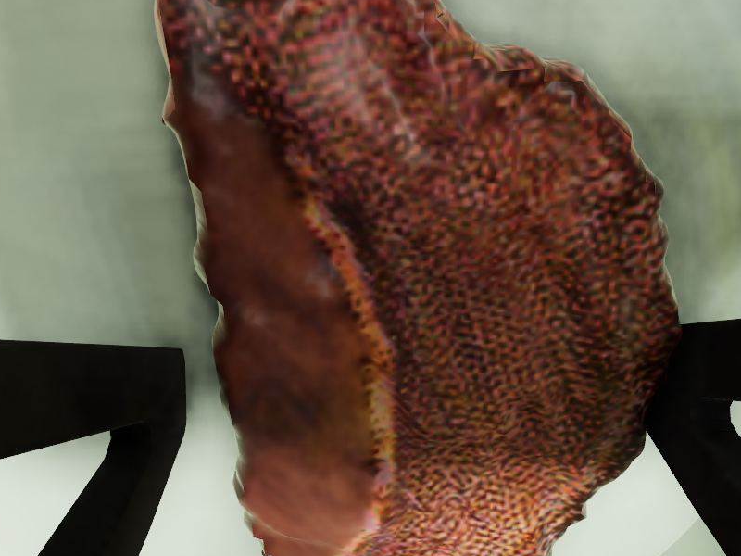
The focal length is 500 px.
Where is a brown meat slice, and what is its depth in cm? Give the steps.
Location: (397, 339)
Edges: (214, 330), (668, 242)
Span in pixels = sqrt((668 - 214)^2 + (330 - 242)^2) = 462 px
True span ≈ 6.1 cm
Distance = focal length * true span / span in pixels = 500 * 6.1 / 462 = 6.6 cm
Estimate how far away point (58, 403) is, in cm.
5.1
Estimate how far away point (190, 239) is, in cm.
7.5
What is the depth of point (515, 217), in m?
0.063
